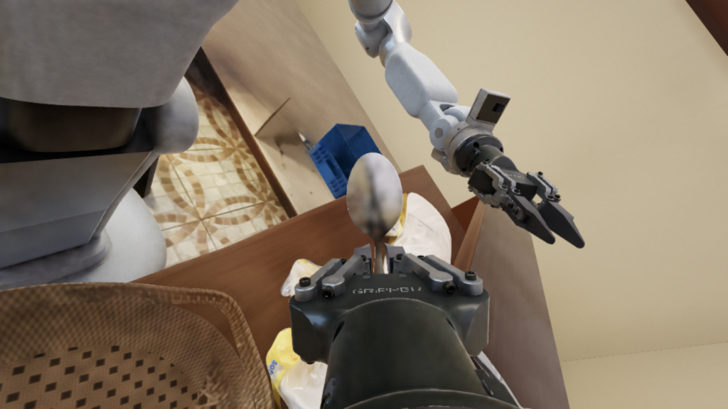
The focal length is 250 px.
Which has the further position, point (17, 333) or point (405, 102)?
point (405, 102)

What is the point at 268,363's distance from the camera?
444mm

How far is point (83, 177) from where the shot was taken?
362 mm

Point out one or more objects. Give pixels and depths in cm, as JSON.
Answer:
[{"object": "silver spoon", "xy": [377, 182], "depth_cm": 18.1}]

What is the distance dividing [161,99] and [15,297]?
0.278 m

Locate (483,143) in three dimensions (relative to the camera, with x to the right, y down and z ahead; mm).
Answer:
(171, -88, 361)

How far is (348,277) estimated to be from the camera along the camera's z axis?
13.4 cm

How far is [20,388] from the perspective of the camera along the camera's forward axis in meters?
0.291

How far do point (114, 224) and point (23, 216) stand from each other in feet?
1.488

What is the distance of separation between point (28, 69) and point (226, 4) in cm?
16.1

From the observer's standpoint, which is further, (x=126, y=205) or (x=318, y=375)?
(x=126, y=205)

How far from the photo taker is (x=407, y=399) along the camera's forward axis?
4.0 centimetres

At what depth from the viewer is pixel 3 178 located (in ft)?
0.941

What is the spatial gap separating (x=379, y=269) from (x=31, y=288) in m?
0.405

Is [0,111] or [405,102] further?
[405,102]

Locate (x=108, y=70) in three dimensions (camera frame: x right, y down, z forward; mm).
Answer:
(-232, -121, 227)

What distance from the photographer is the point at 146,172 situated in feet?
3.284

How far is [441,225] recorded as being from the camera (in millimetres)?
1134
